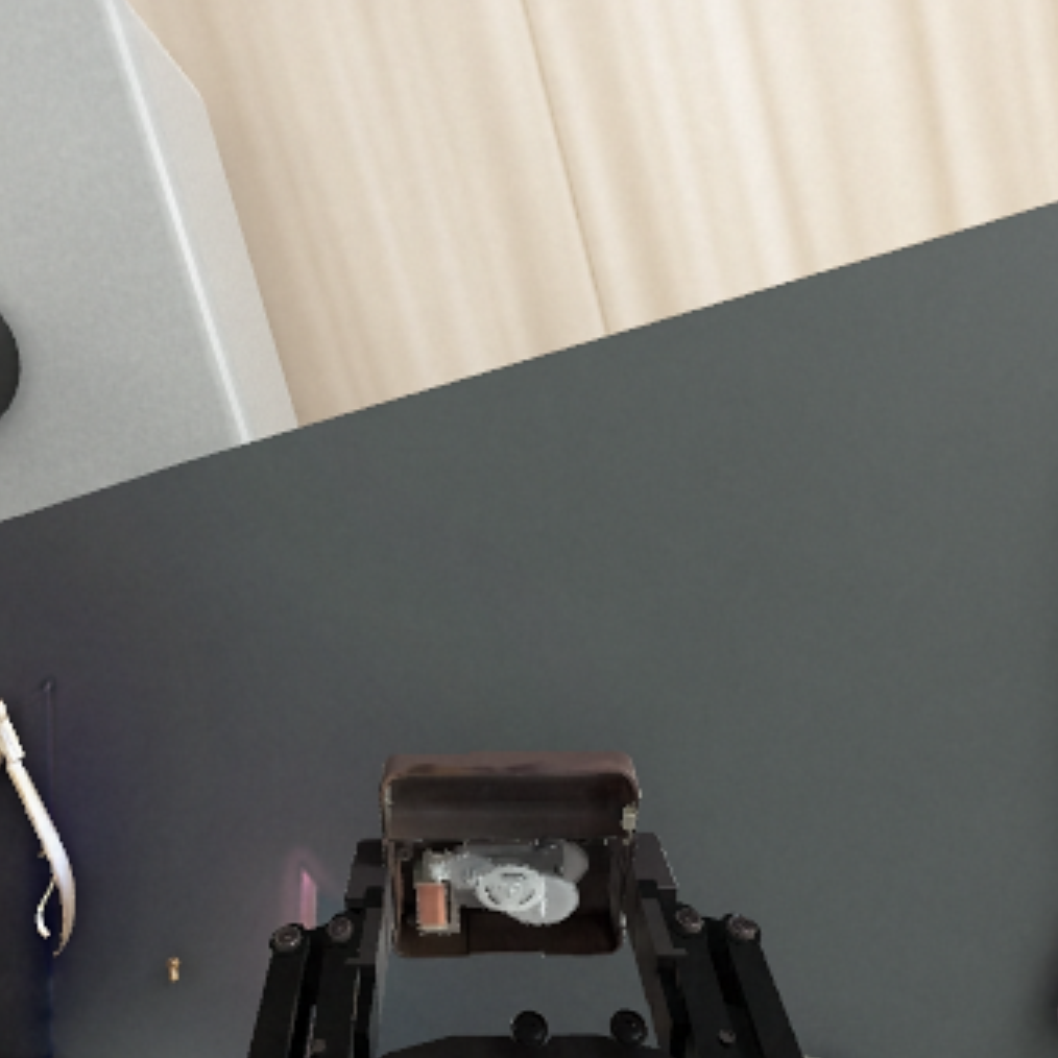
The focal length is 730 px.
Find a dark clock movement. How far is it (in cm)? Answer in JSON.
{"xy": [511, 856], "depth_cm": 15.9}
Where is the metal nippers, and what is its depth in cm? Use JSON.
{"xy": [20, 777], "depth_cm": 23.4}
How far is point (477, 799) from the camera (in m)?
0.163
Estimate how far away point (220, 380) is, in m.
0.642
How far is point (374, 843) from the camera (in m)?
0.167
